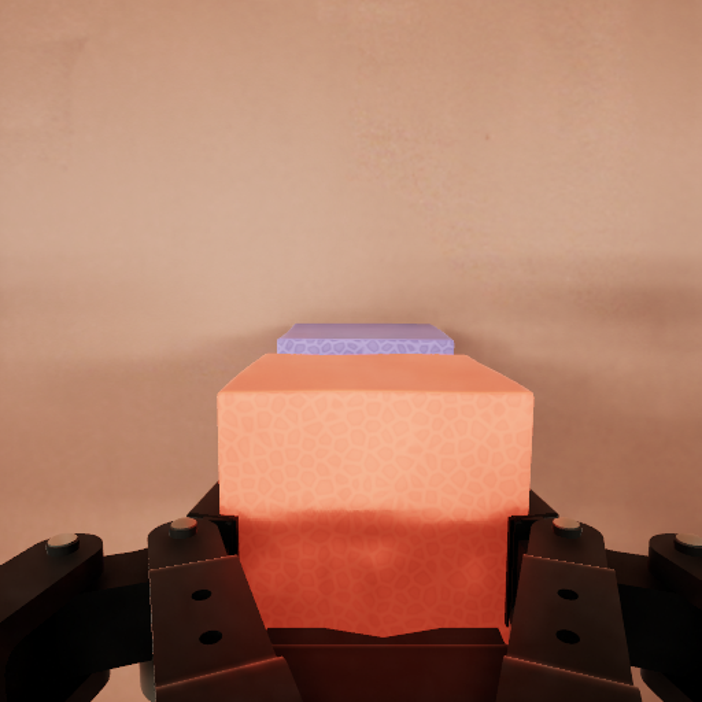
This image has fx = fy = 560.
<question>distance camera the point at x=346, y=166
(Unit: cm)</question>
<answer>23.7 cm</answer>
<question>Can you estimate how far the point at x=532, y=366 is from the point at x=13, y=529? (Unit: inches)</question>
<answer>9.8 in</answer>
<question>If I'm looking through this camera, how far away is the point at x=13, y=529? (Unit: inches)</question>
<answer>10.2 in</answer>
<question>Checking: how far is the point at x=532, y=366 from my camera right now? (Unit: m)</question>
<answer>0.248 m</answer>
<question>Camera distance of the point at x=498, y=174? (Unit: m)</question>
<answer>0.237 m</answer>
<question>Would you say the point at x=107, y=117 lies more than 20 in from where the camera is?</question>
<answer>no</answer>
